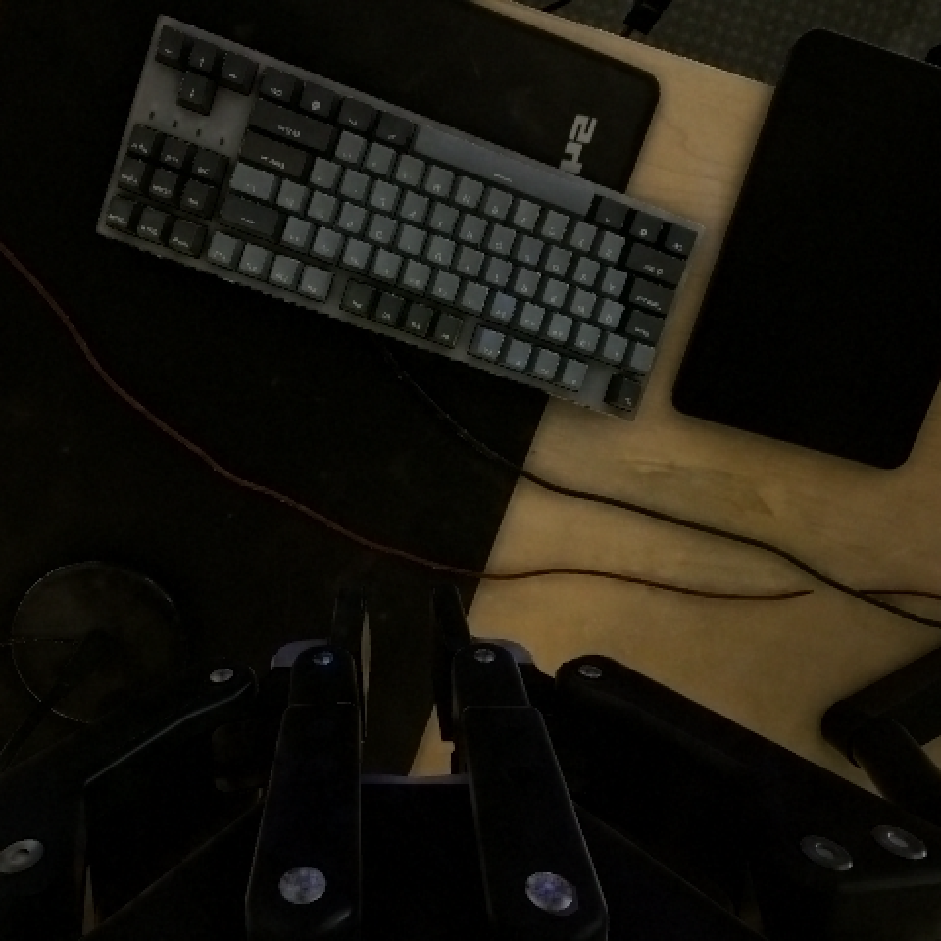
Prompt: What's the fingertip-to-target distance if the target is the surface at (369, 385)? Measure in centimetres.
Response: 29 cm

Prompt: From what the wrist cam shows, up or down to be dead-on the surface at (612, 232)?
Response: up

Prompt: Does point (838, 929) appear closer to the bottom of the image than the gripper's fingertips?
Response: yes

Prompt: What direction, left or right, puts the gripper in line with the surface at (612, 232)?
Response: right

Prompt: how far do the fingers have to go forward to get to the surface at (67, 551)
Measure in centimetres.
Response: 28 cm

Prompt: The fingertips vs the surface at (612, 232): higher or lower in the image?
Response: lower

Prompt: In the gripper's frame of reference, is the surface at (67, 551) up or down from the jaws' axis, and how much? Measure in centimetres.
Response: 8 cm down

